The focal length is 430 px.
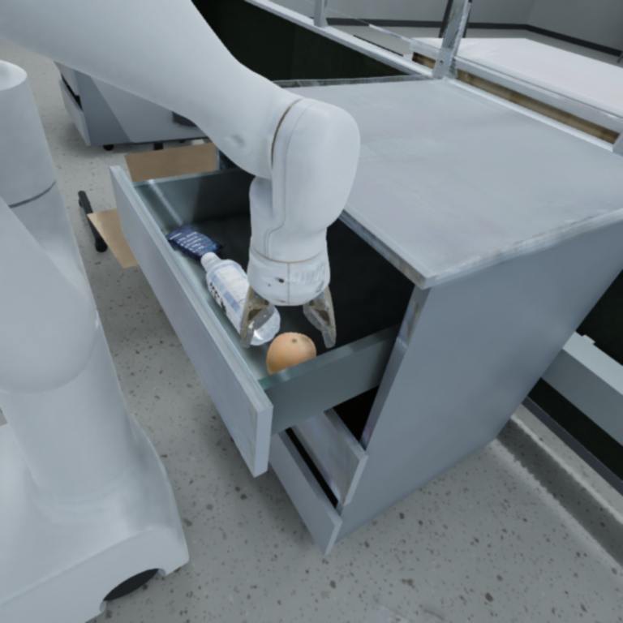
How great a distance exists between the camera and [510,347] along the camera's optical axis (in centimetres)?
77.4

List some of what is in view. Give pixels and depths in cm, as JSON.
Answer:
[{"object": "dark blue snack bar packet", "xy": [195, 240], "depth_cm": 81.8}]

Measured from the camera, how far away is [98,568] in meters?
0.769

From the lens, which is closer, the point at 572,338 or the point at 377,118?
the point at 377,118

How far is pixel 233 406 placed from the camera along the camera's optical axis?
515 mm

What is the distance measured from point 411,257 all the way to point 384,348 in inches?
5.99

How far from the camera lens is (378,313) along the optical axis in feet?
2.465

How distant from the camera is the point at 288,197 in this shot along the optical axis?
377 mm

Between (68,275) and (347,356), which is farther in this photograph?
(347,356)

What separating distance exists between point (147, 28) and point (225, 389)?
392 mm

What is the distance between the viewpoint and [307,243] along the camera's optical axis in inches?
16.90

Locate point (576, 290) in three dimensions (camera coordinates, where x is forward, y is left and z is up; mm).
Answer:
(765, -468, 38)

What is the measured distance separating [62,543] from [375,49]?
1646 millimetres

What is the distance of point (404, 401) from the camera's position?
653 millimetres

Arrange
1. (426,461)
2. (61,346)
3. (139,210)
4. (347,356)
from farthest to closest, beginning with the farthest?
1. (426,461)
2. (139,210)
3. (347,356)
4. (61,346)

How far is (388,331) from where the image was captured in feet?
1.893

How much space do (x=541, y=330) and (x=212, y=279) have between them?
1.990ft

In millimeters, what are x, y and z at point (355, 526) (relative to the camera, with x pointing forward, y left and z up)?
(1007, -103, -501)
